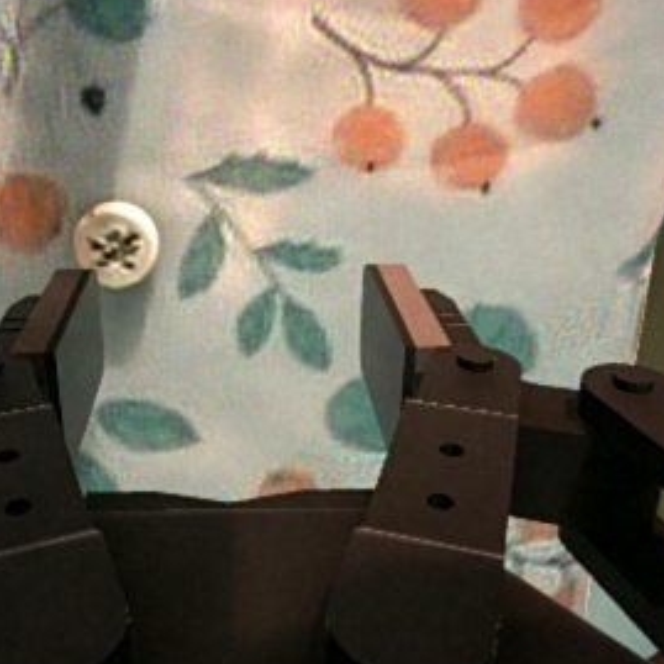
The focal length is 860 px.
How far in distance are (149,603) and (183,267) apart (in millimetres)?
188

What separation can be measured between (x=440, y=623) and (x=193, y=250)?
0.662 ft

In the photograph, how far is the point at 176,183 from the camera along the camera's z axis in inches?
9.64

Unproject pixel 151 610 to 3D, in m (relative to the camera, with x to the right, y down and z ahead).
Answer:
(-0.016, 0.024, 0.075)

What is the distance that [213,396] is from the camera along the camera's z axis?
277 millimetres

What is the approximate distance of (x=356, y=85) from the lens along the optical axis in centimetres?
23.7

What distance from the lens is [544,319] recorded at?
10.76 inches

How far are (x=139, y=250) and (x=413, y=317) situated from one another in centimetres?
12.9

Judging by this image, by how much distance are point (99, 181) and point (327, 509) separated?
0.177m

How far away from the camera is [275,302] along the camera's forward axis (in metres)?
0.264

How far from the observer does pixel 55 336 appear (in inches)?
4.84

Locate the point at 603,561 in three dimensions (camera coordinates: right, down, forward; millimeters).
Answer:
(33, 29, 115)

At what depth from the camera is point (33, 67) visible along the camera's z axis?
0.225m

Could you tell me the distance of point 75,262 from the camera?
0.825 ft

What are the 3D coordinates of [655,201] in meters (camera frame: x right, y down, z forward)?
(0.092, -0.038, 0.261)

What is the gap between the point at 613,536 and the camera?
0.118 m
